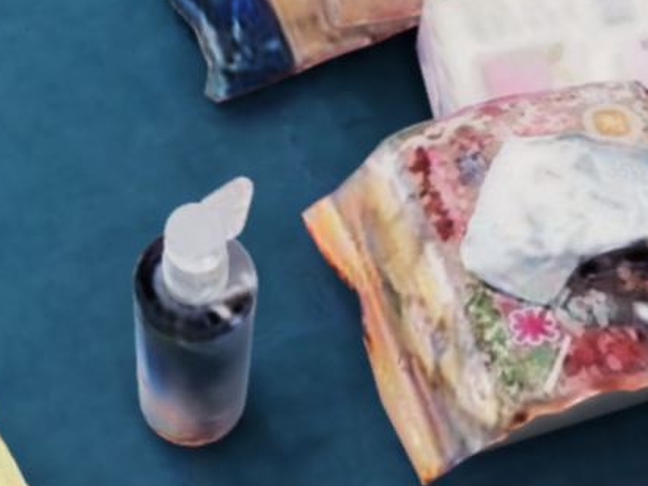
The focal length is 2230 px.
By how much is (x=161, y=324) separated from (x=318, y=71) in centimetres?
22.9

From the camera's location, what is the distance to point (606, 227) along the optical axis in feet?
2.819

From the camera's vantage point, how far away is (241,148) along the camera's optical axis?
3.264 ft

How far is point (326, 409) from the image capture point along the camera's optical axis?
949 millimetres

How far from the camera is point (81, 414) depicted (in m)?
0.943

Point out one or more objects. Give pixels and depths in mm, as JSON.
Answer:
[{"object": "pump bottle", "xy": [173, 373], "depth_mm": 856}, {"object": "packet", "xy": [518, 213], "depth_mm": 852}]

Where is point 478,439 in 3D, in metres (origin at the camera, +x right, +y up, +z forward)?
(0.060, -0.076, 0.868)

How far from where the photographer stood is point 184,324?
0.816 m

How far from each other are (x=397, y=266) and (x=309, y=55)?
0.484ft

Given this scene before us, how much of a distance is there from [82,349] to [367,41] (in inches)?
7.53

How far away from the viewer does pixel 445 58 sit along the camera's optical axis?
0.964 metres

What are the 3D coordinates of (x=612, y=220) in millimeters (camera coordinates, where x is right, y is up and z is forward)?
(110, 8, 860)

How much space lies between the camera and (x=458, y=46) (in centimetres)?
96.6

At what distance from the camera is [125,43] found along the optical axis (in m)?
1.012
